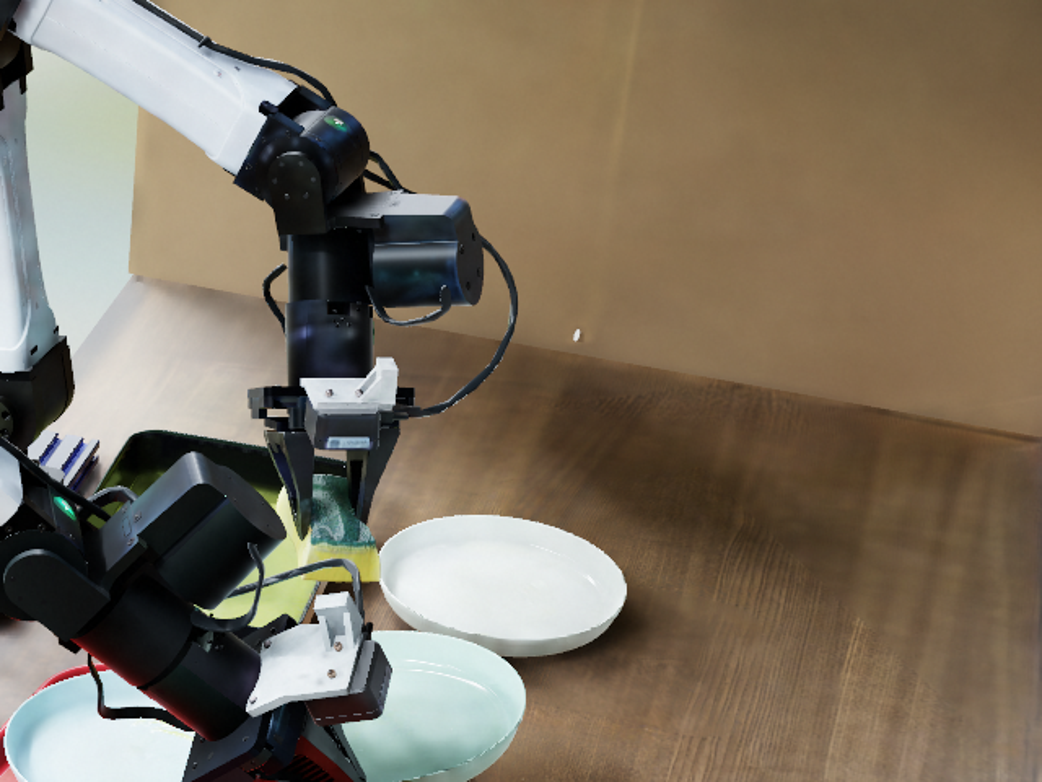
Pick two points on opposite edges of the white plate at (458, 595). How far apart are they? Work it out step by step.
Actual span ≈ 18.1 cm
Edge pixels: (380, 585), (626, 585)
Apparent span = 626 - 380 = 246 px
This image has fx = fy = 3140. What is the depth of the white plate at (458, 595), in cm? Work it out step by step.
Depth = focal length × actual span / apparent span = 3140 × 18.1 / 246 = 231.0 cm
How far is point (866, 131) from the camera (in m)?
2.60
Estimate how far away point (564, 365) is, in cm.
269.2
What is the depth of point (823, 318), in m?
2.67
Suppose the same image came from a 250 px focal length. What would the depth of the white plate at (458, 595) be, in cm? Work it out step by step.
Depth = focal length × actual span / apparent span = 250 × 18.1 / 246 = 18.4 cm
